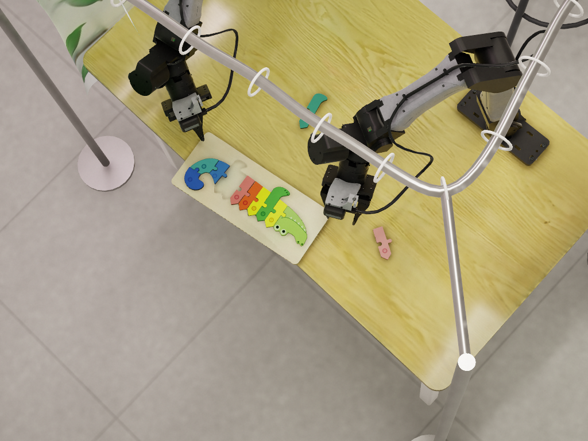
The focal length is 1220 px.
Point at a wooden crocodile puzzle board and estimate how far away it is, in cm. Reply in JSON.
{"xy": [242, 169], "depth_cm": 256.7}
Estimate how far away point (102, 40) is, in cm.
268.0
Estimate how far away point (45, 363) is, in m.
3.25
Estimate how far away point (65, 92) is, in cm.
345.9
